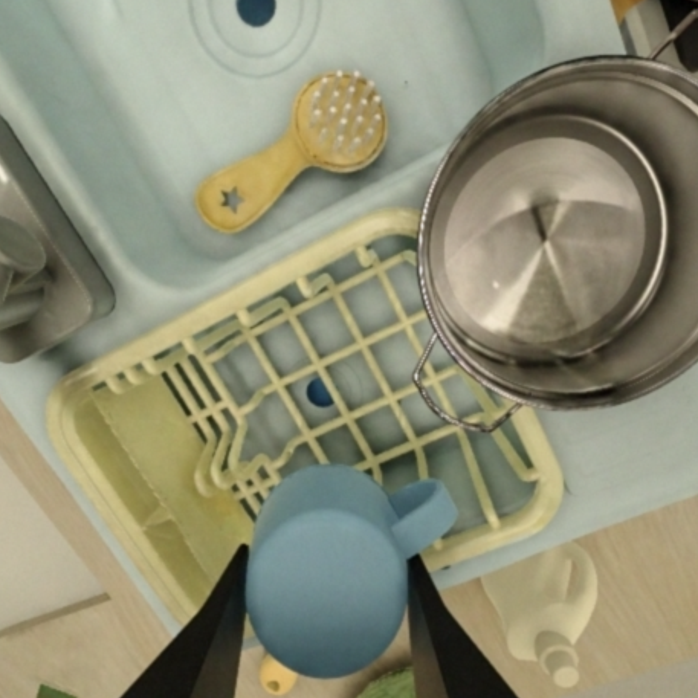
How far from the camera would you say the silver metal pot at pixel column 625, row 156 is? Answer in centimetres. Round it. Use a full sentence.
The distance between the lens and the silver metal pot at pixel column 625, row 156 is 15 cm.

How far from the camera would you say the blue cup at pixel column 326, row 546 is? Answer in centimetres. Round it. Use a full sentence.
The distance between the lens and the blue cup at pixel column 326, row 546 is 14 cm.

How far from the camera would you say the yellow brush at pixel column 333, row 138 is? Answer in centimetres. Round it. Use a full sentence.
The distance between the lens and the yellow brush at pixel column 333, row 138 is 19 cm.

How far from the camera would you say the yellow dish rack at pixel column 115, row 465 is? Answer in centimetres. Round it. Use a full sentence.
The distance between the lens and the yellow dish rack at pixel column 115, row 465 is 20 cm.

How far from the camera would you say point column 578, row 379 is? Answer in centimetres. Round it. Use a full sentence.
The distance between the lens and point column 578, row 379 is 15 cm.

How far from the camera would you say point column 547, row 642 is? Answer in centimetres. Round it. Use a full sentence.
The distance between the lens and point column 547, row 642 is 23 cm.

